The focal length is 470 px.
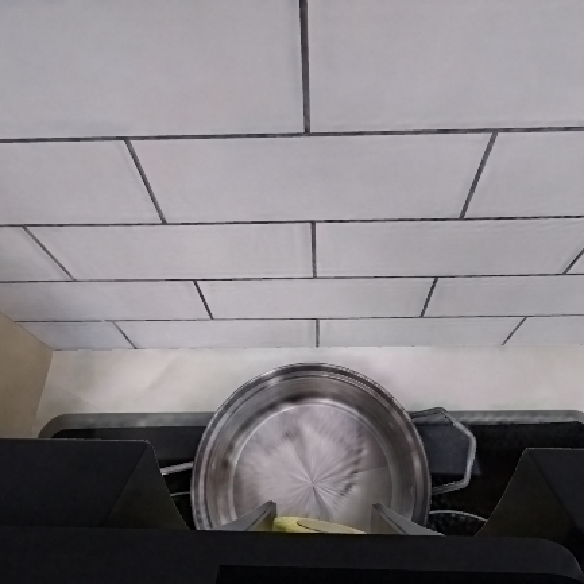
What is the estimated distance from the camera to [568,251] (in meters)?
0.17

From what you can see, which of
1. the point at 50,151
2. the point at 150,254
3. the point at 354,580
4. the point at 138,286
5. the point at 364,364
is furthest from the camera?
the point at 364,364

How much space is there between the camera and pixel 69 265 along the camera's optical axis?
0.19 meters

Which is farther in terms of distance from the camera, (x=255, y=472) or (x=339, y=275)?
(x=255, y=472)

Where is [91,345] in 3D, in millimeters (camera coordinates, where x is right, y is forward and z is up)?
(-109, 258, -29)

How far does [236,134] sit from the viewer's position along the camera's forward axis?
0.13 metres

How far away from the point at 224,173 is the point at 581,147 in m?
0.10

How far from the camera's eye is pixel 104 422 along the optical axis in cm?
23.7

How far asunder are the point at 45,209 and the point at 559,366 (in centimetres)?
24.4

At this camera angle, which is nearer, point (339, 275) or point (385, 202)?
point (385, 202)

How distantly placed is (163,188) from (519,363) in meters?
0.20

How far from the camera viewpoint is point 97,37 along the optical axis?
10.5 cm

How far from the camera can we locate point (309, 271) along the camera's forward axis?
0.610ft

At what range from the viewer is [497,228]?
159 mm

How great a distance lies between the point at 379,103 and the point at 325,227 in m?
0.05

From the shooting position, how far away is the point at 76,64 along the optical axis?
0.362 feet

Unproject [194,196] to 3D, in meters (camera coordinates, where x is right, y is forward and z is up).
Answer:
(-0.030, 0.149, 0.030)

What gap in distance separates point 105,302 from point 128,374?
5.7 centimetres

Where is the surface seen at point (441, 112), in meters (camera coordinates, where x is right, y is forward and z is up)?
(0.038, 0.118, 0.045)

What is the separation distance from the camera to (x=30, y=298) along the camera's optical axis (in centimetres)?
21.1

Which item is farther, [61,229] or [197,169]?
[61,229]

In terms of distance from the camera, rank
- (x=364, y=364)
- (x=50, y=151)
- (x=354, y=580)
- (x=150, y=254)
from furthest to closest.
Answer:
(x=364, y=364) > (x=150, y=254) > (x=50, y=151) > (x=354, y=580)

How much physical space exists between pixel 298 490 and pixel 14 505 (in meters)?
0.19
